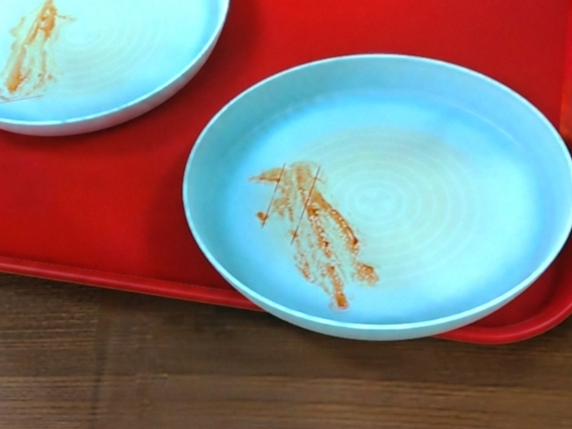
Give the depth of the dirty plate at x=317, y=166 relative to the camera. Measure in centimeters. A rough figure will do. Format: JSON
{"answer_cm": 52}
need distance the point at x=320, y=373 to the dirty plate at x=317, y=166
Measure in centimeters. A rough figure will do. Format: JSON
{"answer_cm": 11}
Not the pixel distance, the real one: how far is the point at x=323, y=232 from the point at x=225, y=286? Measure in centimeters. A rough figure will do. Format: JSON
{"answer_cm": 5}
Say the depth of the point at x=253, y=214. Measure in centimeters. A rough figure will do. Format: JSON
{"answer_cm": 49}
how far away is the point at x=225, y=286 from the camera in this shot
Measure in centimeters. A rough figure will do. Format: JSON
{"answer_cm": 49}
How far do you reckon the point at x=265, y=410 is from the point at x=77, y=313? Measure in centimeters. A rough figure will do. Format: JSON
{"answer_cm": 11}
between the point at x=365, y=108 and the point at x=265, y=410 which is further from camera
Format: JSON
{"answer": "point at x=365, y=108"}
